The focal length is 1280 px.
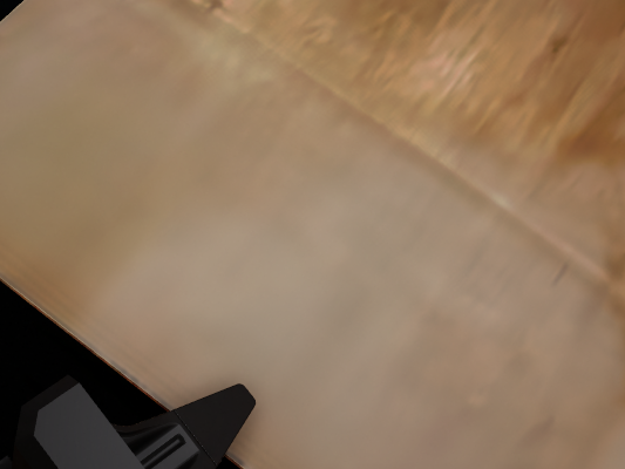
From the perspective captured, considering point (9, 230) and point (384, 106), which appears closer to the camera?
point (9, 230)

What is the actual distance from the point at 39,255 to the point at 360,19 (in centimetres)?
19.2

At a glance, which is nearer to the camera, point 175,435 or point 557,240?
point 175,435

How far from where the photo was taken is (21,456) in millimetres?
413

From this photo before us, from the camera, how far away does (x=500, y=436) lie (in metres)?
0.541

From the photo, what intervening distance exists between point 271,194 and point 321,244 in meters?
0.032

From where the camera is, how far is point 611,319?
575mm

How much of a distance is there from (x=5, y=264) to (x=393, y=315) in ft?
0.539

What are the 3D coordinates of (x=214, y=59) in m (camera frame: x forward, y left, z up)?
(0.586, 0.045, 0.080)

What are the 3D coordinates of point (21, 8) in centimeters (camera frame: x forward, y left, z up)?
(57.6, 13.0, 10.1)

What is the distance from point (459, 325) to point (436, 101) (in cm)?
11.1

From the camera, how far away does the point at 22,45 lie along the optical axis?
0.568 metres

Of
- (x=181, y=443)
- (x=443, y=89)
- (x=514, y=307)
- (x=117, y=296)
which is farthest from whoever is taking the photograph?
(x=443, y=89)

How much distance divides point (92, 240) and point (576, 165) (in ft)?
0.750

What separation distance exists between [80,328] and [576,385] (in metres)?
0.214

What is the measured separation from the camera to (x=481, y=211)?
0.583 metres

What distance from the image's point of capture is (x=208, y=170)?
1.846ft

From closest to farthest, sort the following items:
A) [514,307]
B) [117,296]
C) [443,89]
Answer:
[117,296] → [514,307] → [443,89]

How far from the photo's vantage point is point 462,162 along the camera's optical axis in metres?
0.591

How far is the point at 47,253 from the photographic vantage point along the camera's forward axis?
20.96 inches

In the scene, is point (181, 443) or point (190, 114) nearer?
point (181, 443)

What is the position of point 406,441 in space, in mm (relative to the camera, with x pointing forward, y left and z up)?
(532, -39, -86)

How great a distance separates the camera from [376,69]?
602 mm
